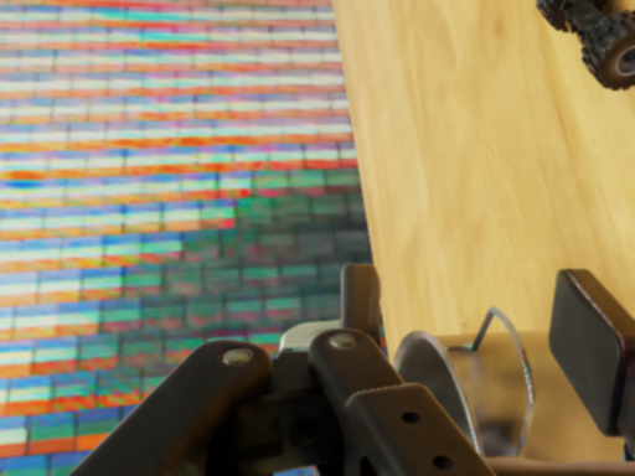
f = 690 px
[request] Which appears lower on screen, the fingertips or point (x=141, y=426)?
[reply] Point (x=141, y=426).
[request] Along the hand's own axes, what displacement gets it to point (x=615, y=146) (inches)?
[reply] 2.4 inches to the right, 0.9 inches up and 2.8 inches forward.
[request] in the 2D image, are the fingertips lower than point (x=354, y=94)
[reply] Yes.
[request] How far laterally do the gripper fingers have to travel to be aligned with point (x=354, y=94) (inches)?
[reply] 0.6 inches to the left.
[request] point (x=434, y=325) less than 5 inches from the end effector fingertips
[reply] No.
